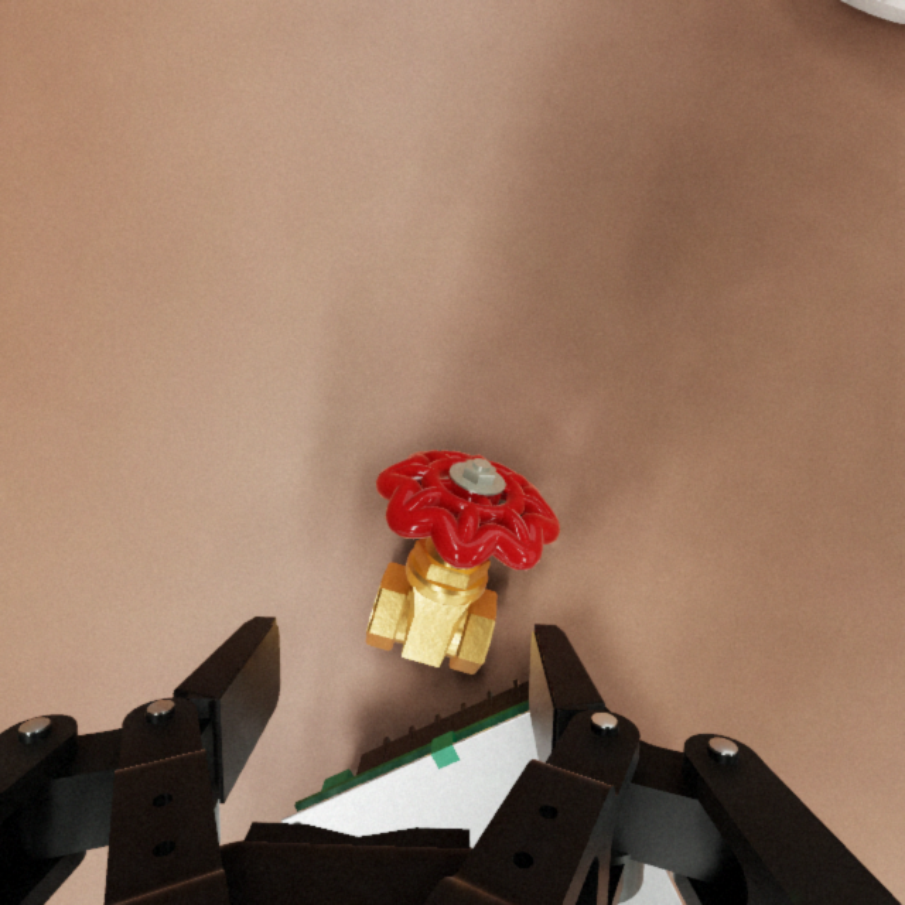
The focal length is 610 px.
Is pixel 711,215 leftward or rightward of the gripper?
right
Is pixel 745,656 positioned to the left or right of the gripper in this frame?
right
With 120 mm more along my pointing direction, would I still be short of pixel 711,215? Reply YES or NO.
NO
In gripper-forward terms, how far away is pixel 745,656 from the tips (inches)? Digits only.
2.1
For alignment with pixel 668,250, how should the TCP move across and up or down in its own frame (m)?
0.080 to the right and 0.110 up
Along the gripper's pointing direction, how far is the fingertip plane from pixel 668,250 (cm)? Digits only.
5.4
